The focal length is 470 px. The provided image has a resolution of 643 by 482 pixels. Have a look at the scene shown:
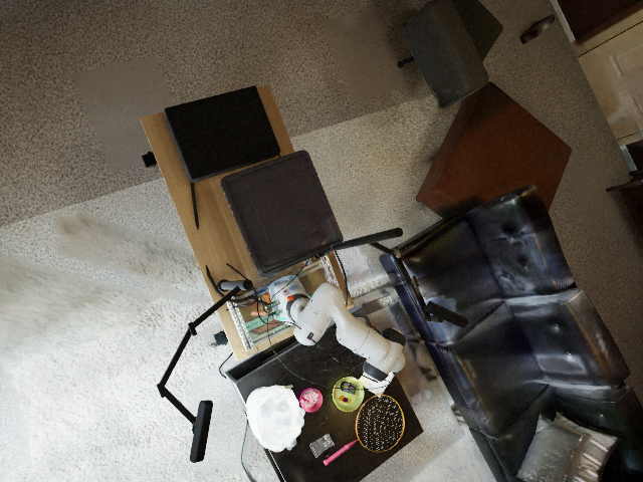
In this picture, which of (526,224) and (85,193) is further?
(526,224)

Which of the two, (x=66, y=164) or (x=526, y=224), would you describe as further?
(x=526, y=224)

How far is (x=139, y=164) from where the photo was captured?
266.0 cm

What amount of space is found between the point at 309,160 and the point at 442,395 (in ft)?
6.539

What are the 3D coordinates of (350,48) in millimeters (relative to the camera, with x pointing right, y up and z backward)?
(197, 1326, -3216)

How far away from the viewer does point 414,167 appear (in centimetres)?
329.0

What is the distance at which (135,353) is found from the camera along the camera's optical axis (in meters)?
2.546

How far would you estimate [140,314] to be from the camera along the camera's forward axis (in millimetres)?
2576

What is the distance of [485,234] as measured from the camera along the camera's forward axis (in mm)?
2932

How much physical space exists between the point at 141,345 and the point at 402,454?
5.825ft

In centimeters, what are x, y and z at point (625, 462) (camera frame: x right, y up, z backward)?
(187.7, -136.8, -288.2)

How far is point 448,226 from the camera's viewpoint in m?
2.990

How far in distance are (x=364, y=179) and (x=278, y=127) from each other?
1.065m

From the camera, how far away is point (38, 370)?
2384 millimetres

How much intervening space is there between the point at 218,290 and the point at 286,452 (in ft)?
3.196

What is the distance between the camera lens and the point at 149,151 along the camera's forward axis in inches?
105.77

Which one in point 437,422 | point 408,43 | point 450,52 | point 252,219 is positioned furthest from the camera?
point 437,422
